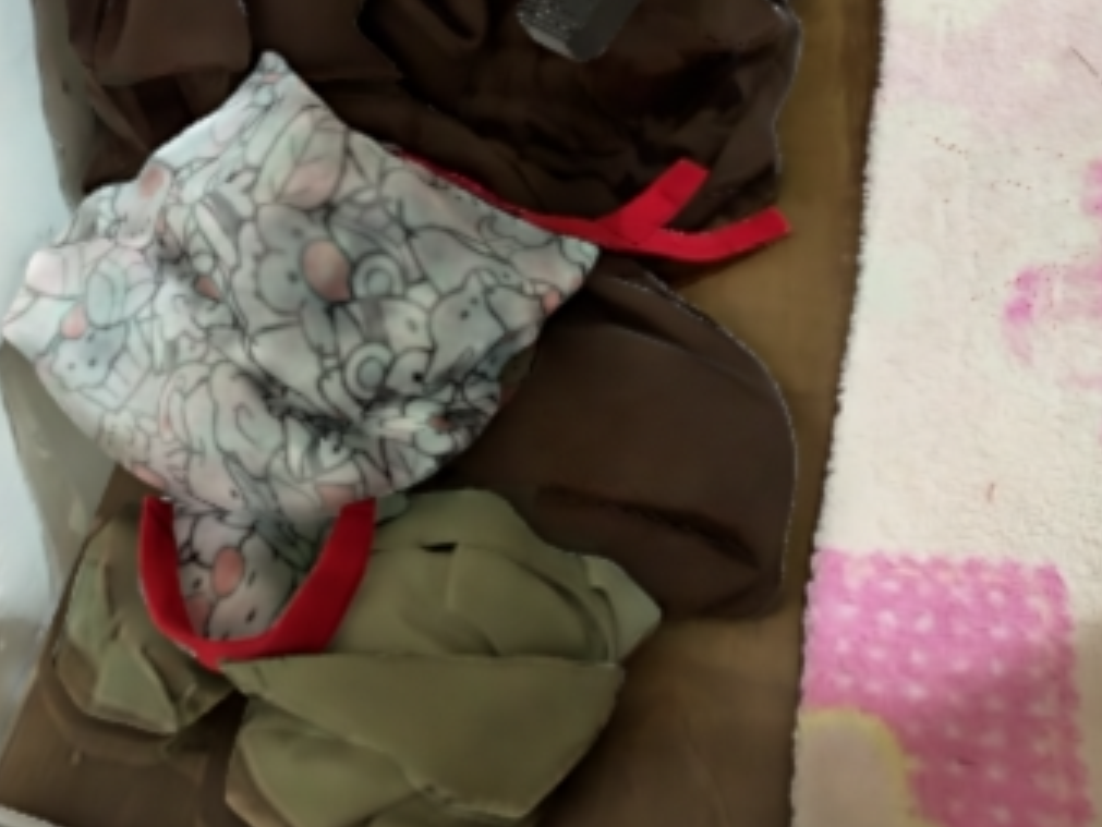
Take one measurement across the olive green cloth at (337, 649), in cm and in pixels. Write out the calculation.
True size ≈ 10.7 cm
Endpoints: (239, 816), (430, 493)
Size in the image = √((430 - 239)² + (816 - 493)²) = 375 px
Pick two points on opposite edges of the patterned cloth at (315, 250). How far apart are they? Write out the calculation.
True size ≈ 13.1 cm
Endpoints: (199, 121), (480, 432)
Size in the image = √((480 - 199)² + (432 - 121)²) = 419 px
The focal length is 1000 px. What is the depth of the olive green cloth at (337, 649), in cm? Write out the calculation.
Depth = focal length · true size / size in the image = 1000 · 10.7 / 375 = 28.5 cm
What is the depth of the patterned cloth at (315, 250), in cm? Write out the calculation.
Depth = focal length · true size / size in the image = 1000 · 13.1 / 419 = 31.3 cm
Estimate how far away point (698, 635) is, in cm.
29.5
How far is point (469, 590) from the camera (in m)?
0.282
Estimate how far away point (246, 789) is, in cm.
27.0
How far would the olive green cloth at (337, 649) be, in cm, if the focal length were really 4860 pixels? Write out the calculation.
Depth = focal length · true size / size in the image = 4860 · 10.7 / 375 = 138.7 cm
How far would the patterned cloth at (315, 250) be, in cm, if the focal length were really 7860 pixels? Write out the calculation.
Depth = focal length · true size / size in the image = 7860 · 13.1 / 419 = 245.7 cm
